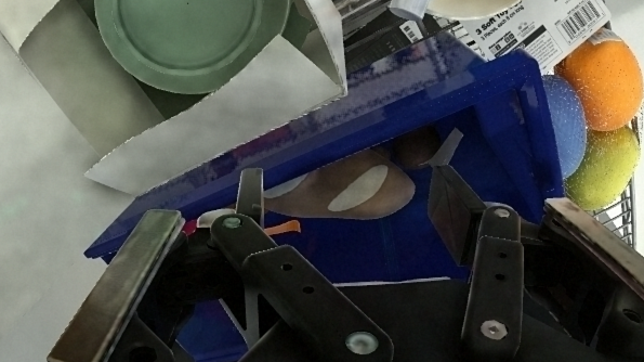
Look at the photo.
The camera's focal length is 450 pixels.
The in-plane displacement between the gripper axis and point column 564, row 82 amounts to 7 inches right and 1 inch up.
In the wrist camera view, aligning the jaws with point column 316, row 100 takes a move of 0 inches left and 1 inch up.
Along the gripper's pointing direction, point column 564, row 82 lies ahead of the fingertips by 5 inches.
